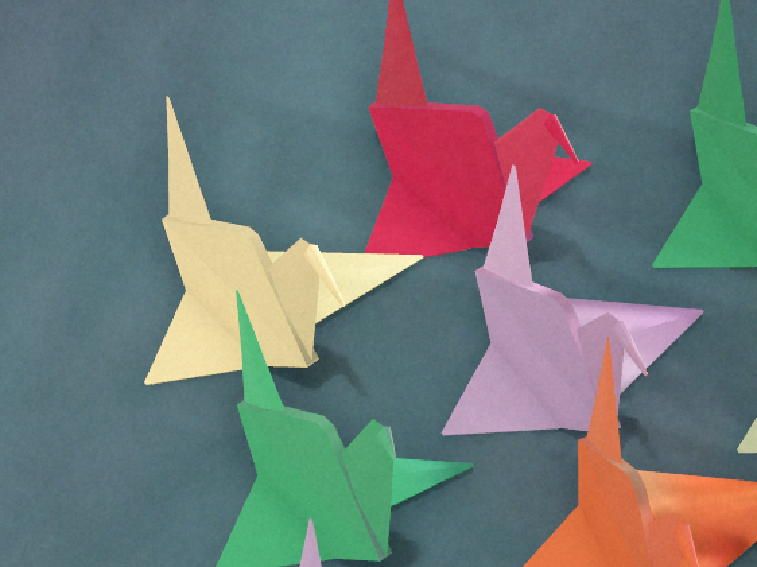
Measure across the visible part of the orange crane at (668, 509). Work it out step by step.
Physical size ≈ 3.2 cm
Edges: (578, 472), (753, 544)
Size in the image = sqrt((753 - 578)^2 + (544 - 472)^2) = 189 px
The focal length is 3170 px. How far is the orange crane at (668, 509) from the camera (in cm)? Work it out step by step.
Depth = focal length * physical size / size in the image = 3170 * 3.2 / 189 = 53.7 cm
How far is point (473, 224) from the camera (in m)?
0.578
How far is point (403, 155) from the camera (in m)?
0.585
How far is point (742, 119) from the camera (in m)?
0.570
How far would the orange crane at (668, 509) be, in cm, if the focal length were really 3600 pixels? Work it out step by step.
Depth = focal length * physical size / size in the image = 3600 * 3.2 / 189 = 61.0 cm
